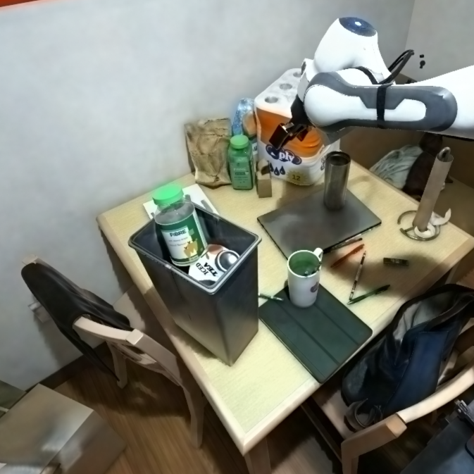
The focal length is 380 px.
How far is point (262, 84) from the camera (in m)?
1.458
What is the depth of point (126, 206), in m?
1.325
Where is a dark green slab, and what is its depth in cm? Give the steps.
Pixel: (322, 323)
Endpoints: (280, 290), (348, 359)
Size in the image = sqrt((348 - 280)^2 + (359 - 290)^2) = 97 px
Real size: about 25.3 cm
Distance from the camera = focal length * real size / size in the image = 380 * 25.3 / 97 = 99.1 cm
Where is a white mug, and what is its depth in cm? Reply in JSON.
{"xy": [300, 260], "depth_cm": 99.2}
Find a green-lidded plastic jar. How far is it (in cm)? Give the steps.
Pixel: (177, 226)
Endpoints: (162, 239), (200, 225)
Size in the image = sqrt((200 - 162)^2 + (239 - 225)^2) = 40 px
Real size: about 7.9 cm
Distance from the camera = focal length * real size / size in the image = 380 * 7.9 / 40 = 75.0 cm
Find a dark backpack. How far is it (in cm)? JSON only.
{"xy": [432, 330], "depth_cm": 90.8}
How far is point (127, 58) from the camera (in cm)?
108.3
